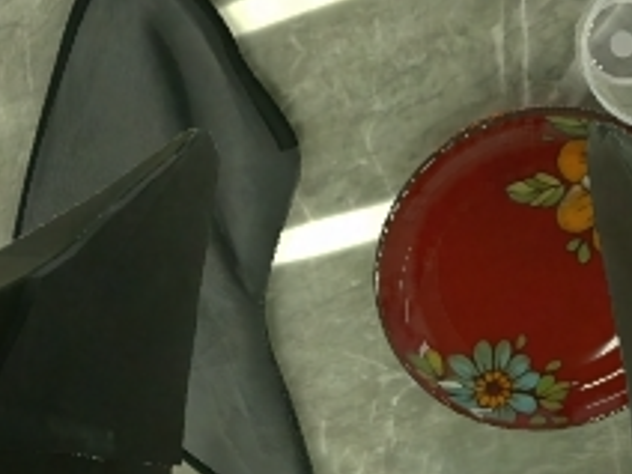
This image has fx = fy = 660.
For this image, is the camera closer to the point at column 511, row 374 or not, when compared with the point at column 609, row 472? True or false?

true

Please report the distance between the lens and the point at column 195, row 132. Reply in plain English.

14.0 cm from the camera.

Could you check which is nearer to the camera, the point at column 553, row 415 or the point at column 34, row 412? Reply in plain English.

Looks like the point at column 34, row 412.

